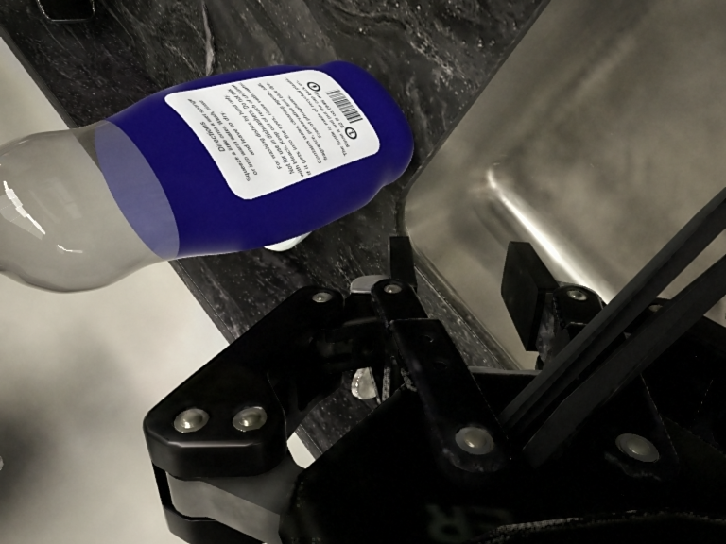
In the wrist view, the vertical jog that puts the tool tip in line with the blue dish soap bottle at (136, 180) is 19 mm up.
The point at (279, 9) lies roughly 291 mm from the fingertips.
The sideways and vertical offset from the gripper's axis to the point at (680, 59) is 179 mm right and 59 mm up.
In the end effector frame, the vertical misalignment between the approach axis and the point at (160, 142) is 31 mm up.
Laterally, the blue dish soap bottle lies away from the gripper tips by 131 mm left.
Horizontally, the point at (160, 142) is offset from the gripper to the left.
